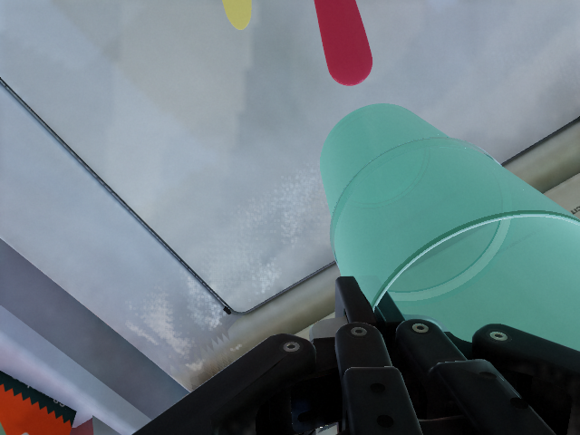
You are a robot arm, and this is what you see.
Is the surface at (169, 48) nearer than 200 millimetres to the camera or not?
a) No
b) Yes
a) No
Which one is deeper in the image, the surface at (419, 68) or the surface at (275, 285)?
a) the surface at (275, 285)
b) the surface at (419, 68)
a) the surface at (275, 285)
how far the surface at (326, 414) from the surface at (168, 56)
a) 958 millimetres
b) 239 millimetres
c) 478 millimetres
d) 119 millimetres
b) 239 millimetres
